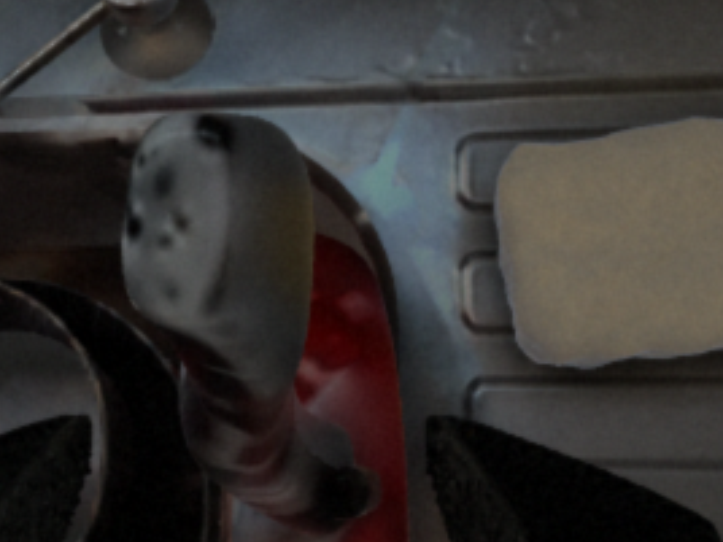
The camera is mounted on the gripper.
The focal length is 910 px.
Query: How far does the frying pan near <238, 214> lie from the point of view of this shot, in mm? Just the number.
Result: 89
Query: How far does the spot at <308, 397> lie from the point of view of this shot, in mm? Just the number.
Result: 266
Query: How far does the spot at <643, 106> lie from the point of view of this shot, in mm? Just the number.
Result: 335
Query: How far does the spot at <187, 341> lie from the point of view of this shot, in mm? Just the number.
Result: 95
Query: How far does the spot at <616, 44> lie from the point of view of this shot, in mm? Just the number.
Result: 335
Query: How far does the spot at <713, 473> lie from the point of view of this shot, in mm? Just the number.
Result: 307
Query: The spot at <446, 470> or the spot at <497, 413>, which one's closer?
Result: spot at <446, 470>
Query: Can you measure the frying pan near <238, 214> to the spot at <187, 341>, in mm? Just the number.
Result: 16
